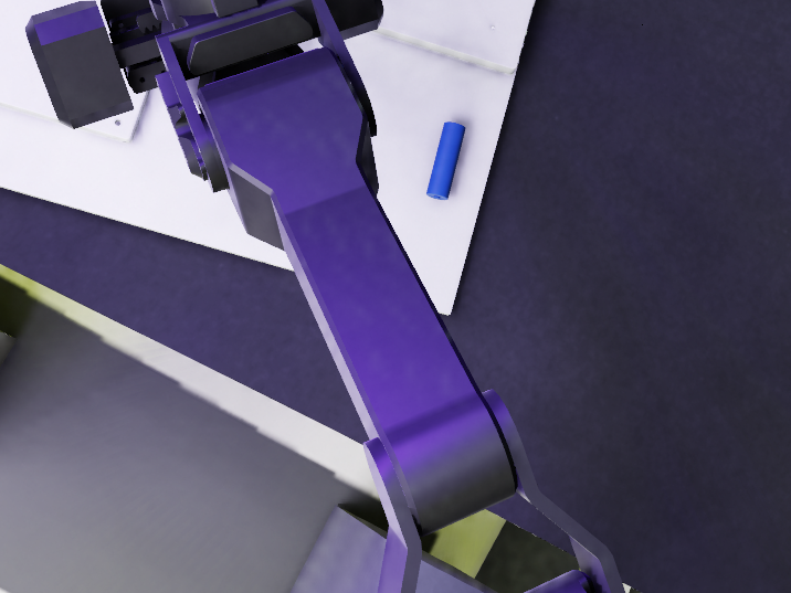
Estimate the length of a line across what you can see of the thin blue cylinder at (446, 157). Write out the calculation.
Physical size ≈ 5.1 cm
Endpoints: (436, 198), (455, 122)
Size in the image = √((455 − 436)² + (198 − 122)²) = 78 px
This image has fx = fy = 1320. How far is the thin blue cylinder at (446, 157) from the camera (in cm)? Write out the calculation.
Depth = focal length × physical size / size in the image = 1320 × 5.1 / 78 = 86.3 cm
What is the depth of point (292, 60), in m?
0.574
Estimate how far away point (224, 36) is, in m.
0.581
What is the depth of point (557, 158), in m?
0.892
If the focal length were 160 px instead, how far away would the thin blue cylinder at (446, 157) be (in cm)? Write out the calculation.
Depth = focal length × physical size / size in the image = 160 × 5.1 / 78 = 10.5 cm
